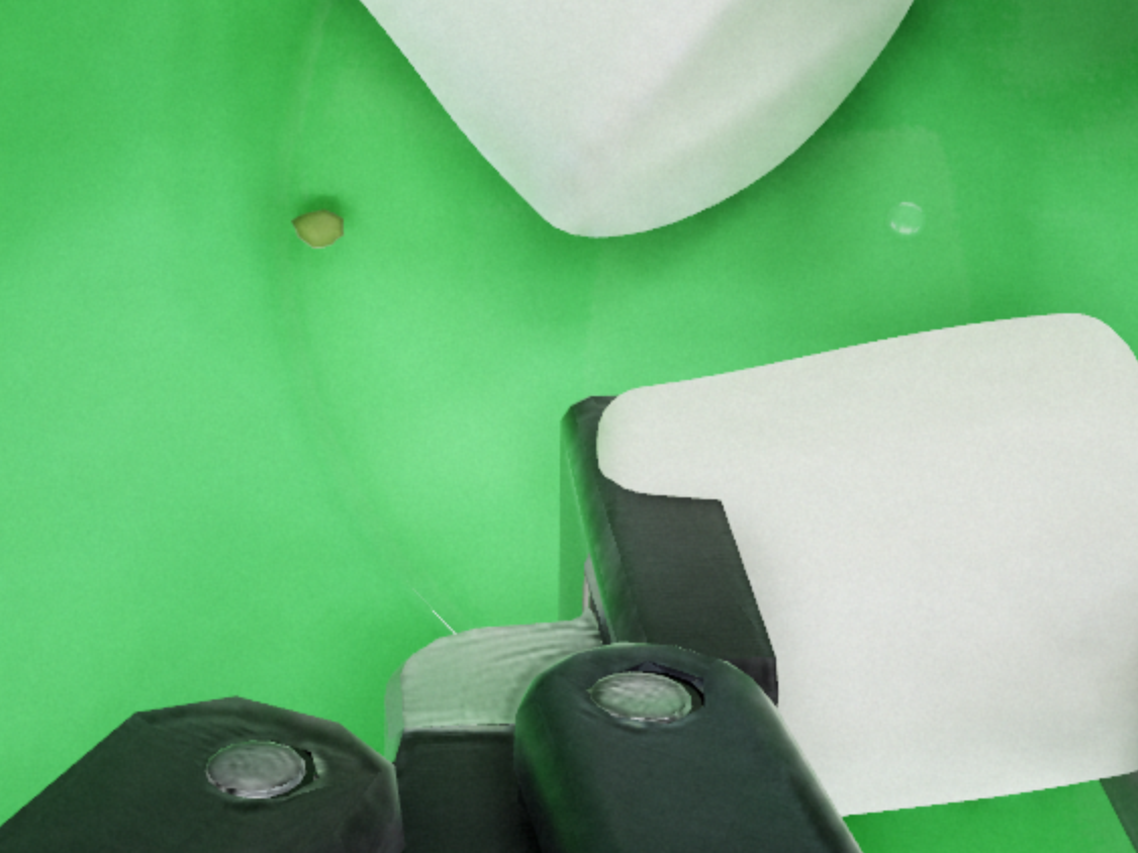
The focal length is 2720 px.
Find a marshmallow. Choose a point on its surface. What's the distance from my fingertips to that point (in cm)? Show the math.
Where the fingertips would meet: pixel (867, 532), depth ≈ 17.0 cm
Marshmallow: pixel (1041, 593), depth ≈ 14.6 cm
Forward = object depth - fingertip depth = 14.6 - 17.0 = -2.4 cm
Right of the fingertips ≈ 0.4 cm
Down from the fingertips ≈ 0.2 cm
Straight-line distance = √(forward² + right² + down²) = √((-2.4)² + 0.4² + 0.2²) = 2.4 cm
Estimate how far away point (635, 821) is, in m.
0.114
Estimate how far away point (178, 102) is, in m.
0.185
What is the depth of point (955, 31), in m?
0.187
